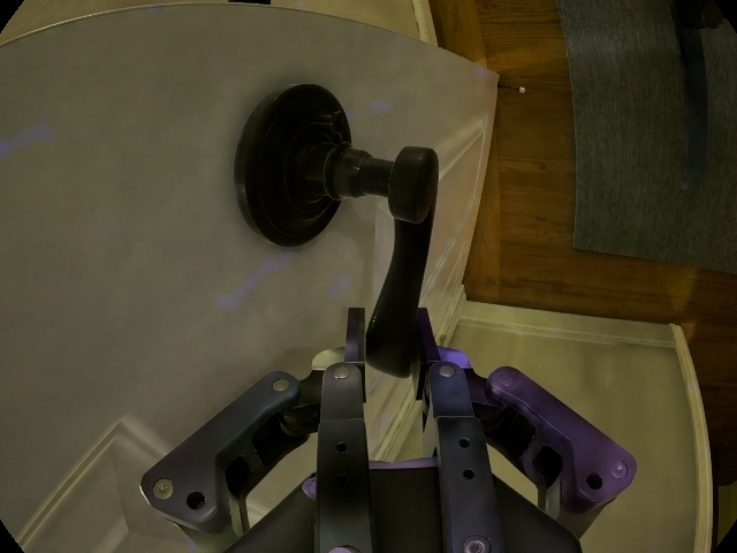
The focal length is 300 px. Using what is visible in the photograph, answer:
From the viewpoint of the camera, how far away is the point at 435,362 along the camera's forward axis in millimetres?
100

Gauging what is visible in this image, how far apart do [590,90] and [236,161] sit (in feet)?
3.202

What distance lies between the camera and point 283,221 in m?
0.107

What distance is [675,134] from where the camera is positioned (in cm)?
49.3

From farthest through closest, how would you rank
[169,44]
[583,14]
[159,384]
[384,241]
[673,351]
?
[673,351] → [583,14] → [384,241] → [159,384] → [169,44]

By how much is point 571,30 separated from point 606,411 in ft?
3.647

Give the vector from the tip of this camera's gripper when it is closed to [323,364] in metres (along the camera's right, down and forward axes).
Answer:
(-0.024, 0.008, -0.034)

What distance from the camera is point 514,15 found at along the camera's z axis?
1.870ft

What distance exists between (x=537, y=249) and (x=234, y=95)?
1.099 meters

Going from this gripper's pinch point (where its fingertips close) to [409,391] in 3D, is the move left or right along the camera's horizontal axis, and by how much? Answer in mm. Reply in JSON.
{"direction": "right", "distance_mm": 94}

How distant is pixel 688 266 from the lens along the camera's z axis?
0.653 meters

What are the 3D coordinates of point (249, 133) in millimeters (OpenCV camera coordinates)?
(-36, -44, 81)

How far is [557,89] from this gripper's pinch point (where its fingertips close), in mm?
931

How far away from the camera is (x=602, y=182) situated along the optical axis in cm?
71.6

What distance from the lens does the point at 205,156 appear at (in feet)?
0.243

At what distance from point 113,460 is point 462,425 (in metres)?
0.122

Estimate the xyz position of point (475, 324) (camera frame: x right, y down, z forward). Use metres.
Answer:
(0.414, 0.186, 1.123)

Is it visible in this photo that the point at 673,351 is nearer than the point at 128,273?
No

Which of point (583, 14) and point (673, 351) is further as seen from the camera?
point (673, 351)

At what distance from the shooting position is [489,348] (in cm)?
100.4

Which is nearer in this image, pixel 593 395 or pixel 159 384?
pixel 159 384

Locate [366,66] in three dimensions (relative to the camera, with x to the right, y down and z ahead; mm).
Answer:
(-1, -106, 129)

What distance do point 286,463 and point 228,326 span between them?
0.458ft

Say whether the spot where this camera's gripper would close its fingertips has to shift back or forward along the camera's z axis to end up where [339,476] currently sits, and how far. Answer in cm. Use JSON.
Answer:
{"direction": "back", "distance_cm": 8.1}

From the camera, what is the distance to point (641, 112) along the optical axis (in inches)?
20.84

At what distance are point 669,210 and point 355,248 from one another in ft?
3.561

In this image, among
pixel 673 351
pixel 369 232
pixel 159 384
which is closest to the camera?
pixel 159 384
